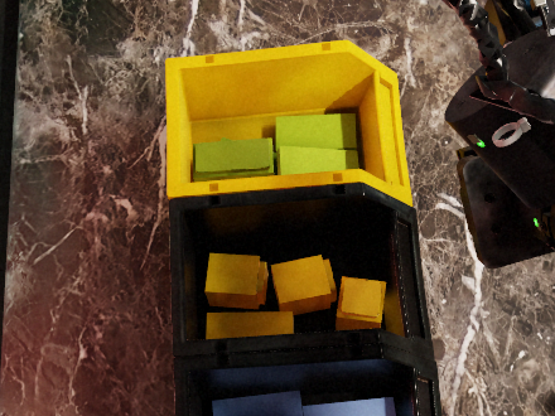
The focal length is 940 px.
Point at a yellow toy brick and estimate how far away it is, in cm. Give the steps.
Location: (239, 275)
Edges: (206, 279), (267, 283)
Size in pixels = √((267 - 206)² + (283 - 279)²) = 61 px
True size ≈ 4.7 cm
Distance from the camera = focal length · true size / size in pixels = 940 · 4.7 / 61 = 72.4 cm
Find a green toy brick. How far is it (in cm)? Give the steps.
Location: (341, 138)
Edges: (276, 132), (355, 131)
Size in pixels = √((355 - 276)² + (132 - 131)²) = 79 px
True size ≈ 6.3 cm
Distance from the camera = focal length · true size / size in pixels = 940 · 6.3 / 79 = 75.0 cm
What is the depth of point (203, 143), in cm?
74.8
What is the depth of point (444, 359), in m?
0.692
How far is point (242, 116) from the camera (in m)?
0.785
